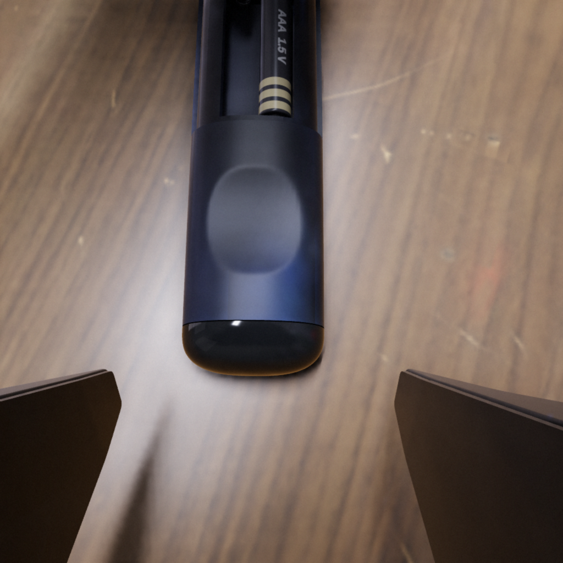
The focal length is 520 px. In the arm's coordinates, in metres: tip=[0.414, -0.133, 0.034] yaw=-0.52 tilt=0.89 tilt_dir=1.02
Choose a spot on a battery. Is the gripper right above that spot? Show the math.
Battery: at (280, 89)
Where the gripper would land: (259, 389)
Offset right in the picture: about 0.006 m
Offset up in the picture: about 0.090 m
Picture right, in the arm's axes = (cos(yaw), sin(yaw)) = (cos(-0.52), sin(-0.52)) = (0.868, -0.497)
Picture up, in the arm's axes = (-sin(yaw), cos(yaw)) = (0.497, 0.868)
Move = offset right * picture right + offset up * picture up = 0.006 * (0.868, -0.497) + 0.090 * (0.497, 0.868) = (0.050, 0.075) m
New position = tip + move = (0.414, -0.133) + (0.050, 0.075) = (0.464, -0.058) m
Length of the move = sqrt(0.050^2 + 0.075^2) = 0.090 m
Lined up (within 0.02 m)? 0.090 >= 0.02, so no
